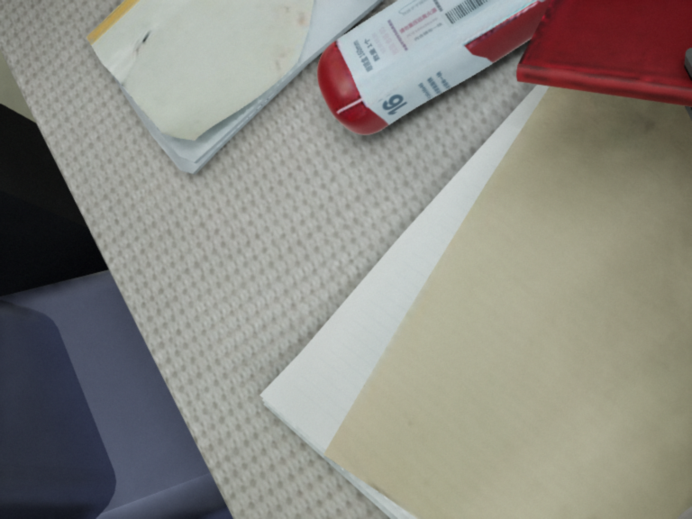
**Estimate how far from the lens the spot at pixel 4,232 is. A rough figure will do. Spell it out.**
Thirty-five inches

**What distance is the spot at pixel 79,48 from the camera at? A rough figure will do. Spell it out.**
Twenty-seven inches

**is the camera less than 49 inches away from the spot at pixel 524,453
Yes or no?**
Yes

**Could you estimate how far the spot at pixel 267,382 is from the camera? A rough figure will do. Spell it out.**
Twenty-three inches

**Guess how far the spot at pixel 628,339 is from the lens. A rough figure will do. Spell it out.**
Twenty inches

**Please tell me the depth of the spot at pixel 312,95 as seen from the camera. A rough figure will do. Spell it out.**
Twenty-four inches

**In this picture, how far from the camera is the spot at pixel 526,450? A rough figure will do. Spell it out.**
Twenty inches

